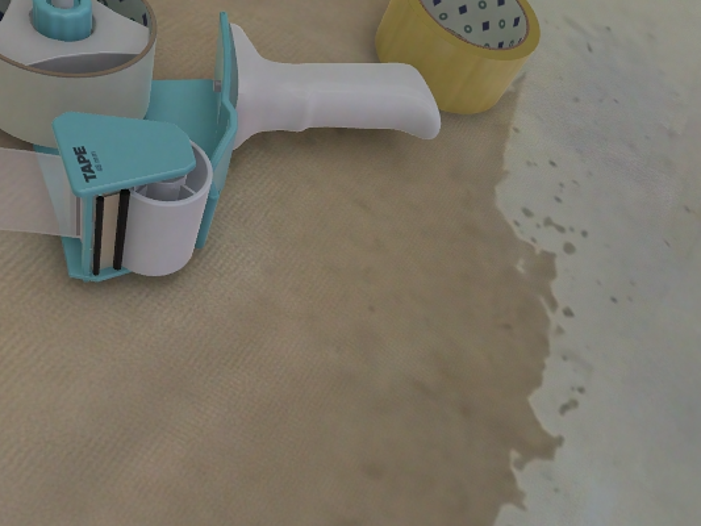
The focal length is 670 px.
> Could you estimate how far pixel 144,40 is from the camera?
Around 0.308 m.
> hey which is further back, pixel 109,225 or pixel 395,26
Pixel 395,26.
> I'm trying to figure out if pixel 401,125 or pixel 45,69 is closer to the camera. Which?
Pixel 45,69.
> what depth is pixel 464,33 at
Around 0.474 m.
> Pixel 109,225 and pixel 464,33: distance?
Around 0.312 m.
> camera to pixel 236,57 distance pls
Around 0.318 m.
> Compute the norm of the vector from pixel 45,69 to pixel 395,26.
Around 0.211 m.
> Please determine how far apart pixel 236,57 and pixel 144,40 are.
Around 0.042 m.
